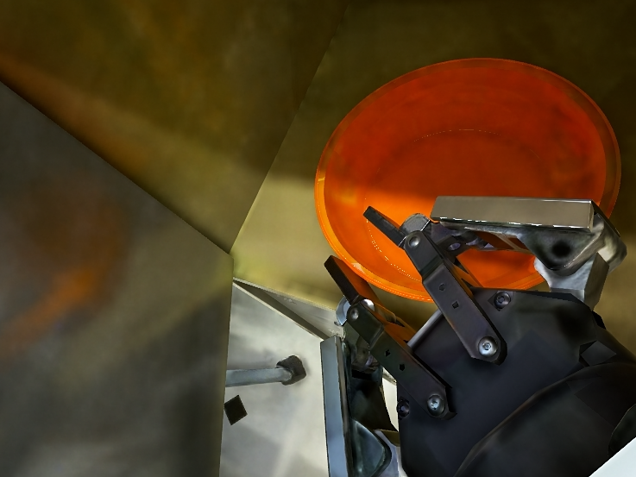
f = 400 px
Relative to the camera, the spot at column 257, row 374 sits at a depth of 954 millimeters.
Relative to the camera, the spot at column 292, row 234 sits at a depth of 297 millimeters.
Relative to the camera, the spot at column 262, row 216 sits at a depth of 313 millimeters.
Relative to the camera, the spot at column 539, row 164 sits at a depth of 250 millimeters.
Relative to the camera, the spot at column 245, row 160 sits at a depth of 305 millimeters.
